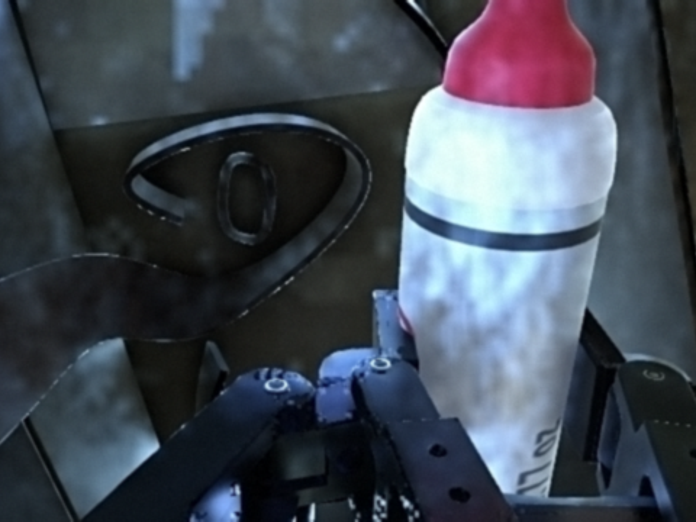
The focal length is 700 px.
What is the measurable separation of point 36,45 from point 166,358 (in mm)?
151

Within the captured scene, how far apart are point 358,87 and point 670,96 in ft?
0.539

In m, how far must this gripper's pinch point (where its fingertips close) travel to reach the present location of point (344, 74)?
0.172

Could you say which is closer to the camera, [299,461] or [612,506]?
[612,506]

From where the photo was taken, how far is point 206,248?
32.6 cm

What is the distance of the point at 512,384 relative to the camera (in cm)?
13.6

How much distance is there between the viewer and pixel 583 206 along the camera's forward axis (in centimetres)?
12.3

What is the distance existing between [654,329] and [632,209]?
0.045 metres

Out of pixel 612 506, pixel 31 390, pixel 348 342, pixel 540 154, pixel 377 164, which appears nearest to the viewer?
pixel 612 506

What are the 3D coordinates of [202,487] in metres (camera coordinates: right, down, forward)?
(-0.019, 0.030, 0.093)

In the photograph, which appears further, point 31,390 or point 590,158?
point 31,390

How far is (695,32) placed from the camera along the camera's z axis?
190 millimetres

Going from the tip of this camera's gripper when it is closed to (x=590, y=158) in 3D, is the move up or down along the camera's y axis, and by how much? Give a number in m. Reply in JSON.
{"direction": "up", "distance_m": 0.034}

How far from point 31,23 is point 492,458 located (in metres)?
0.253

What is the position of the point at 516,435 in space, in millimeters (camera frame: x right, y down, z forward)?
(34, 36, 142)

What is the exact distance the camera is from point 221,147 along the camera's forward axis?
313 mm

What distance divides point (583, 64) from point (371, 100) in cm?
20.5

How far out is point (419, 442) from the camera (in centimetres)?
9.7

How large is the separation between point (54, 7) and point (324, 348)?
7.62 inches

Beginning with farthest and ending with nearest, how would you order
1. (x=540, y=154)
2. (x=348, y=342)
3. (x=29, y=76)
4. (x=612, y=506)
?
(x=348, y=342) → (x=29, y=76) → (x=540, y=154) → (x=612, y=506)

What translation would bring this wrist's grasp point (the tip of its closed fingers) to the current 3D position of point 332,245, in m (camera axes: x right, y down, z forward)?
(-0.037, -0.024, 0.164)

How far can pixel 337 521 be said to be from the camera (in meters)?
0.352

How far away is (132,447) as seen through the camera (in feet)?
0.969

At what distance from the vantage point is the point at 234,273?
328 millimetres

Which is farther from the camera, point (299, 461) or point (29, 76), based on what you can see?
point (29, 76)

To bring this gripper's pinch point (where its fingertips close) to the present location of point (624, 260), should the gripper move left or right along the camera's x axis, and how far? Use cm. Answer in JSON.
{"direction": "right", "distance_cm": 7.1}

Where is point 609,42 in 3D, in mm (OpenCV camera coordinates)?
(82, -69, 219)
